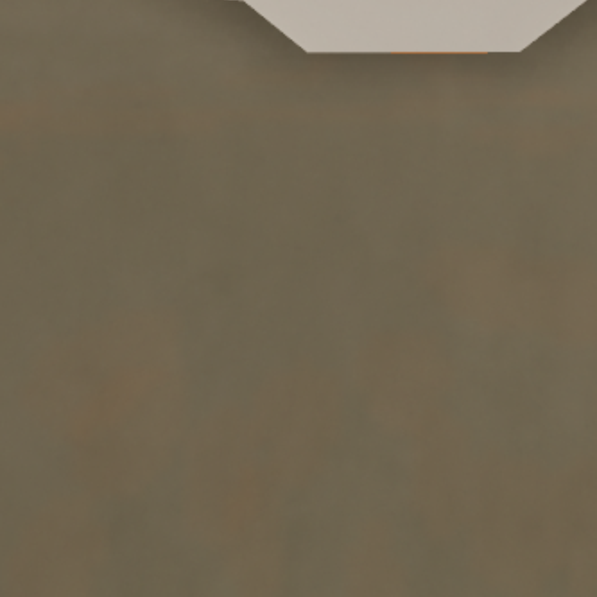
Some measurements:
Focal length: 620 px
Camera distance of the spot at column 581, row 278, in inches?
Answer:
Around 2.9 inches.
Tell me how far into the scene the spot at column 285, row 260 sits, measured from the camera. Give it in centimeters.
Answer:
Around 8.3 centimeters.
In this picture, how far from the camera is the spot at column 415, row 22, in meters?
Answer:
Around 0.030 meters.
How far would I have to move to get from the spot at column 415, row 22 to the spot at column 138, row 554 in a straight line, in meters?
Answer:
Around 0.075 meters.
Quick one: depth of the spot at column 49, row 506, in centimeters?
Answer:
Around 7.1 centimeters.
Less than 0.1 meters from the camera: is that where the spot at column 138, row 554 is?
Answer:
Yep.
